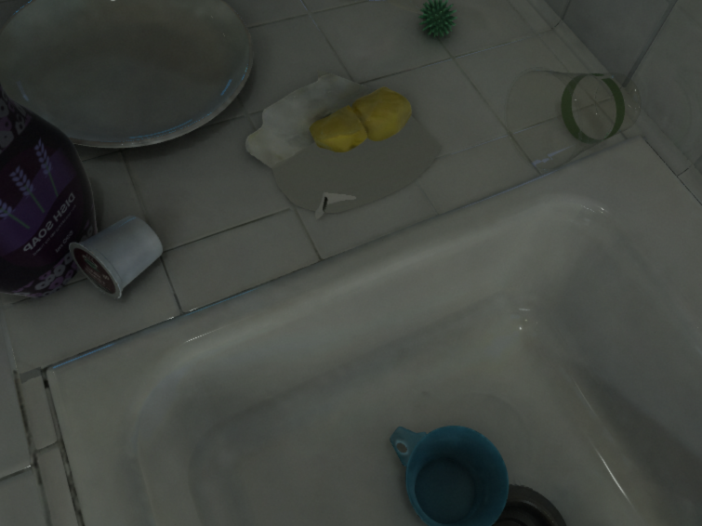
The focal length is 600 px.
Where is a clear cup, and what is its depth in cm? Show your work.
Position in the image: (544, 136)
Opposite edges: (504, 116), (632, 126)
Size in pixels = √((632 - 504)² + (126 - 116)²) = 128 px
Actual size ≈ 12.2 cm
Distance from the camera = focal length · actual size / size in pixels = 600 · 12.2 / 128 = 57.2 cm
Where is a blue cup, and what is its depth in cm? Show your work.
Position in the image: (443, 488)
Opposite edges: (407, 490), (503, 459)
Size in pixels = √((503 - 407)² + (490 - 459)²) = 101 px
Actual size ≈ 9.3 cm
Distance from the camera = focal length · actual size / size in pixels = 600 · 9.3 / 101 = 55.2 cm
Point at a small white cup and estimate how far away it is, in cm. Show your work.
Position in the image: (103, 253)
Opposite edges: (87, 278), (144, 221)
Size in pixels = √((144 - 87)² + (278 - 221)²) = 81 px
Actual size ≈ 5.9 cm
Distance from the camera = focal length · actual size / size in pixels = 600 · 5.9 / 81 = 43.7 cm
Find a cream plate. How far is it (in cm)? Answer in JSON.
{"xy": [120, 74], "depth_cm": 55.1}
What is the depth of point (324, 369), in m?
0.591
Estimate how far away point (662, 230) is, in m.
0.545
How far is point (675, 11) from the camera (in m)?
0.539
